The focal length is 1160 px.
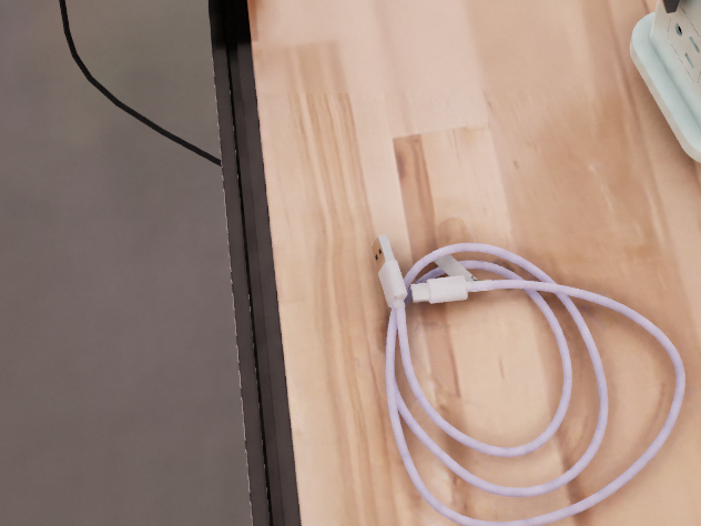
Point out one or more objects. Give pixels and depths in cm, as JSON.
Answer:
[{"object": "purple coiled cable", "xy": [430, 291], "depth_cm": 49.6}]

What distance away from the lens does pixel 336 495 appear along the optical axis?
1.574 feet

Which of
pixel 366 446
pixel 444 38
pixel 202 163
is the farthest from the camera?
pixel 202 163

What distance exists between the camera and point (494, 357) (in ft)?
1.629

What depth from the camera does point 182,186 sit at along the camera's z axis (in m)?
1.521

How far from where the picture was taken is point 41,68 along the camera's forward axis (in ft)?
5.322

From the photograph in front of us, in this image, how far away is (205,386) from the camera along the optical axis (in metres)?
1.405

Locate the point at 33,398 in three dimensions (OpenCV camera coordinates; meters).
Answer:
(-0.384, 0.164, 1.422)

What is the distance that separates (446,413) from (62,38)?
50.90 inches

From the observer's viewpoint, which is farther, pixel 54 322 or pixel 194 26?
pixel 194 26

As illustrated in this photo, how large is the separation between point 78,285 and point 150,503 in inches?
11.79

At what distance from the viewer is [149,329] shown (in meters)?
1.444

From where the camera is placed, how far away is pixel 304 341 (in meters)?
0.509

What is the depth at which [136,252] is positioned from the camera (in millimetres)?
1489

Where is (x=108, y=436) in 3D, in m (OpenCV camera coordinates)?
(-0.287, 0.206, 1.393)

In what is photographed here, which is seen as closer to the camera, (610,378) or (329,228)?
(610,378)

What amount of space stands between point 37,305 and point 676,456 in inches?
44.54

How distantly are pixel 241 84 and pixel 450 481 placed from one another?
21.9cm
